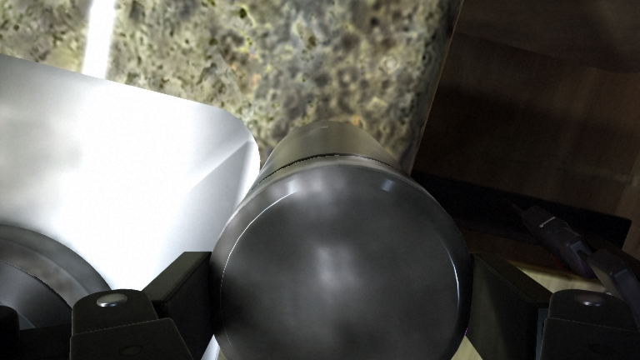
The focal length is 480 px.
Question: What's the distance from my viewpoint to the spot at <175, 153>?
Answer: 0.446 metres

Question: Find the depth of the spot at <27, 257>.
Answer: 0.425 metres

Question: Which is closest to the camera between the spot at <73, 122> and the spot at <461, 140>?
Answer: the spot at <73, 122>

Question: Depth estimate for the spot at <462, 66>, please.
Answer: 1.114 metres

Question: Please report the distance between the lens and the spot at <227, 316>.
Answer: 0.115 metres

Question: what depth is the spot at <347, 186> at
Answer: 0.109 metres

